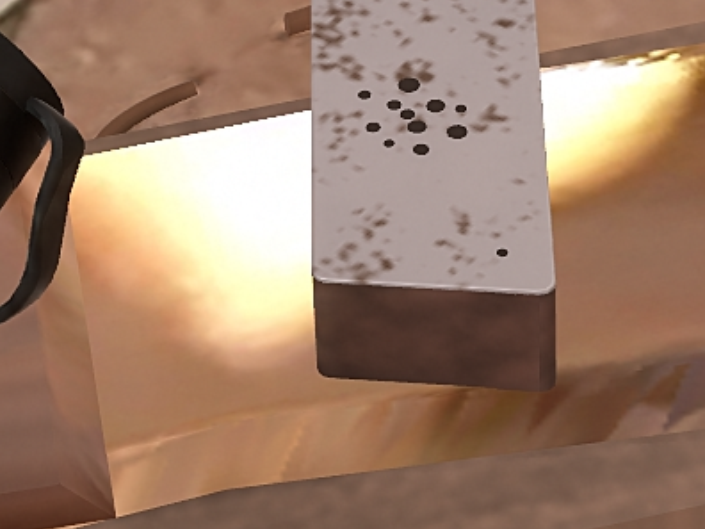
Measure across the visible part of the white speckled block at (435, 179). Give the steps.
Real size ~ 6.1 cm
Edges: (311, 179), (548, 179)
Apparent size = 548 - 311 = 237 px
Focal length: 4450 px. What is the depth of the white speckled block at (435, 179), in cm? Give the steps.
Depth = focal length * real size / apparent size = 4450 * 6.1 / 237 = 114.5 cm
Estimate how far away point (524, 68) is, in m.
1.18
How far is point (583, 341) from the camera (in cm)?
115.5
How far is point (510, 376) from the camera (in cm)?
113.9
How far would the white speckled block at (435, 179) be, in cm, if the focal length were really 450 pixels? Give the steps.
Depth = focal length * real size / apparent size = 450 * 6.1 / 237 = 11.6 cm
